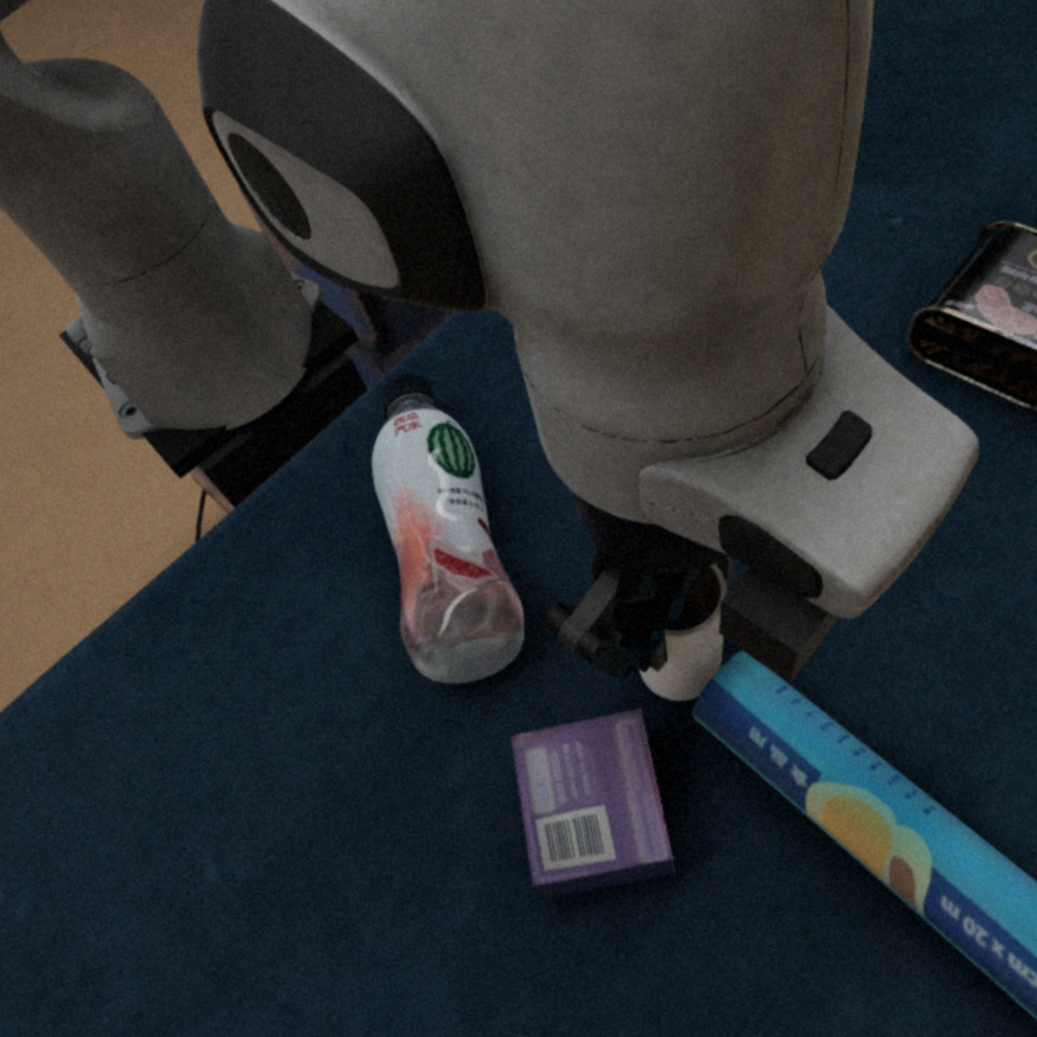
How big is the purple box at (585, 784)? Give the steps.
Physical span ~ 7.8 cm
Edge pixels: (574, 722), (605, 887)
Span in pixels = sqrt((605 - 574)**2 + (887 - 722)**2) = 168 px
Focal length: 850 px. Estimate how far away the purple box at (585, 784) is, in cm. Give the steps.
Distance = focal length * physical span / span in pixels = 850 * 7.8 / 168 = 39.5 cm
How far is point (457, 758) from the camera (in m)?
0.473
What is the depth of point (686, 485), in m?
0.227
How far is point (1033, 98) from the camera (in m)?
0.682
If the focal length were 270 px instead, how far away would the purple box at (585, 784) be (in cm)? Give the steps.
Distance = focal length * physical span / span in pixels = 270 * 7.8 / 168 = 12.5 cm
